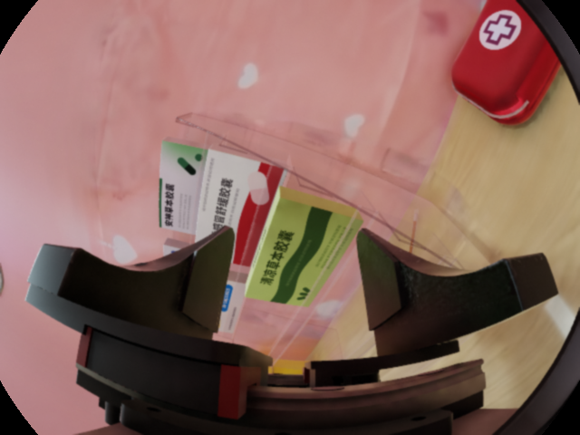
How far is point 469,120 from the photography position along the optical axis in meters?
0.21

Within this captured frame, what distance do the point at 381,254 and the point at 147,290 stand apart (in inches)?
3.82

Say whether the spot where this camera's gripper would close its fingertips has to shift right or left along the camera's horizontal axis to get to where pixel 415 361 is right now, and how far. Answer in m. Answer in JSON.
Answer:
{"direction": "right", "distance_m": 0.042}

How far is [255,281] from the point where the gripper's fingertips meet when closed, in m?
0.10

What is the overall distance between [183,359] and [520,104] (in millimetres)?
278

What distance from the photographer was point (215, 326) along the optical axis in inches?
4.40

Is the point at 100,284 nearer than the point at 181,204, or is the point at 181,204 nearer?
the point at 100,284

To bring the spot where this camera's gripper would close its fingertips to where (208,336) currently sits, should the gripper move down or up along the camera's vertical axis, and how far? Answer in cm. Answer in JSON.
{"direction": "down", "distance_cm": 5.9}

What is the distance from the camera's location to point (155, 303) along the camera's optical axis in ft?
0.21

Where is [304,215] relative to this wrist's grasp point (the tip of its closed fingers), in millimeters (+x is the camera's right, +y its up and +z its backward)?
(9, 7, -30)

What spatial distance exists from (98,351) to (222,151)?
6.91 inches

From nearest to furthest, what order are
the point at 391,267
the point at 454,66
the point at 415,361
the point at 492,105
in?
1. the point at 415,361
2. the point at 391,267
3. the point at 492,105
4. the point at 454,66

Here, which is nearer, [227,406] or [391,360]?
[227,406]

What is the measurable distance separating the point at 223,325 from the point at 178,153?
0.25 metres

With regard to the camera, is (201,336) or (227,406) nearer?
(227,406)

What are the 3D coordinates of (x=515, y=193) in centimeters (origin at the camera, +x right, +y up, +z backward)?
(22.1, 2.4, -14.7)

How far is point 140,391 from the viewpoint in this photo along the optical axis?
0.02m

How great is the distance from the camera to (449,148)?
250 mm

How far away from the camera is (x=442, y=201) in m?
0.25

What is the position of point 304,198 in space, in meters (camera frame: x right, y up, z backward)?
(0.011, 0.014, -0.174)

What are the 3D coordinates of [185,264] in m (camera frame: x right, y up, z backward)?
(-0.044, -0.019, -0.087)

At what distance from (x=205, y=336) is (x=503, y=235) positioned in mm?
262

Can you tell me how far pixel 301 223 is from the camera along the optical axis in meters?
0.18

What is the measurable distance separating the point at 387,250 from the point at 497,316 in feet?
0.22

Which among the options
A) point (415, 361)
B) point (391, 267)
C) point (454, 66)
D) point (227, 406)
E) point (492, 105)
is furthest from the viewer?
point (454, 66)

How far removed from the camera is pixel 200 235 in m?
0.23

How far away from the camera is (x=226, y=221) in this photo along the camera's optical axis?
21.9 cm
